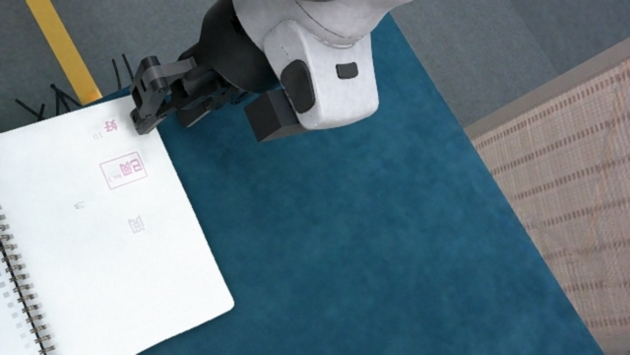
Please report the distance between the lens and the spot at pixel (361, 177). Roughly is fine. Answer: Approx. 65 cm.
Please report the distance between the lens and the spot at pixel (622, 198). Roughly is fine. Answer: Approx. 105 cm.
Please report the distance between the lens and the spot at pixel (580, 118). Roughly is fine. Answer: Approx. 112 cm.
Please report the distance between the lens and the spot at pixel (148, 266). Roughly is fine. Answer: Approx. 53 cm.
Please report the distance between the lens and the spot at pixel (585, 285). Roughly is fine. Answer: Approx. 113 cm.
